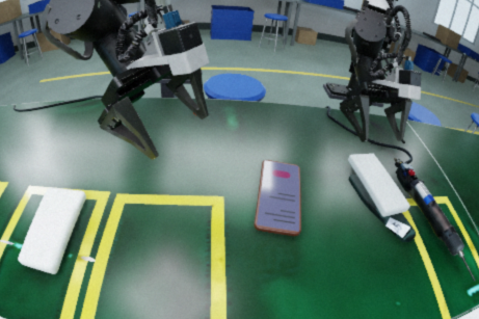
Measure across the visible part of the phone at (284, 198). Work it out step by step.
Actual size ≈ 7.4 cm
Endpoints: (257, 195), (301, 200)
Size in the image = √((301 - 257)² + (200 - 195)²) = 44 px
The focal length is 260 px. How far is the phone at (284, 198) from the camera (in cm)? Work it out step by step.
Depth = focal length × actual size / size in the image = 260 × 7.4 / 44 = 43.7 cm
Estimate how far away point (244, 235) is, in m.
0.377
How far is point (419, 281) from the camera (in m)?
0.314
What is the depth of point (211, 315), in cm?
28.5
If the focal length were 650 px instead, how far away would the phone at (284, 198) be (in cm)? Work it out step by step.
Depth = focal length × actual size / size in the image = 650 × 7.4 / 44 = 109.3 cm
